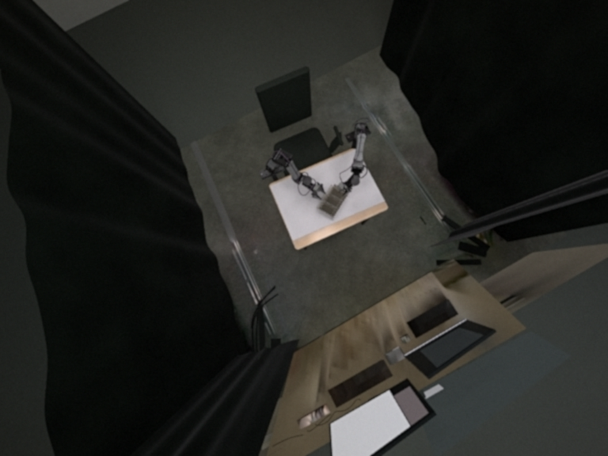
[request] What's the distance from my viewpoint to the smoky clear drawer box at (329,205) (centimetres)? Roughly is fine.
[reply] 175
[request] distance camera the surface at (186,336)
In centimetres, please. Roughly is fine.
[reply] 154
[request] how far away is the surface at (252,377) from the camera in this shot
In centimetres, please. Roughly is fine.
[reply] 151
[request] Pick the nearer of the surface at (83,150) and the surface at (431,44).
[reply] surface at (83,150)
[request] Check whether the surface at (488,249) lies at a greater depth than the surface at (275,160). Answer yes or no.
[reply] Yes
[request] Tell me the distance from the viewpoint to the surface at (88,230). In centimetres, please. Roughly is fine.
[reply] 114
